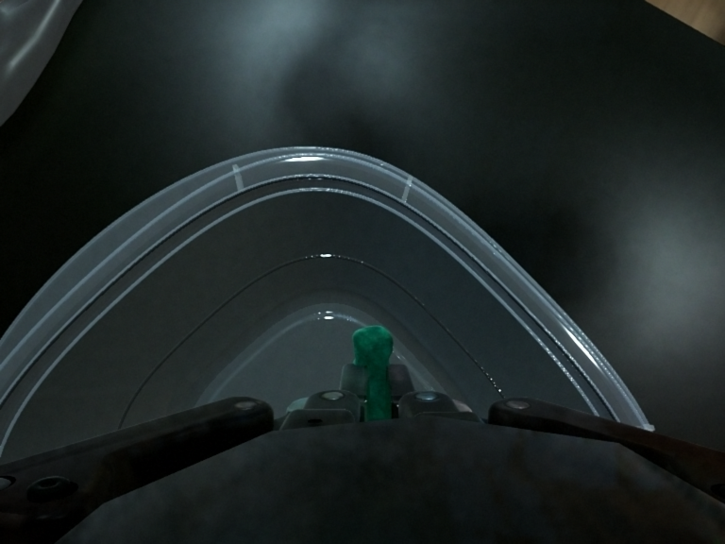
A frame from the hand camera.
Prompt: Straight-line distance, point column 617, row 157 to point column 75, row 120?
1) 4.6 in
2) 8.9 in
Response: 2) 8.9 in

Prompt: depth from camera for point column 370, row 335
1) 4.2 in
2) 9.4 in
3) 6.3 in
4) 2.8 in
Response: 3) 6.3 in

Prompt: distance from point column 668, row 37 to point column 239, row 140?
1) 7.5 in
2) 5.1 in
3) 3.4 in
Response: 1) 7.5 in

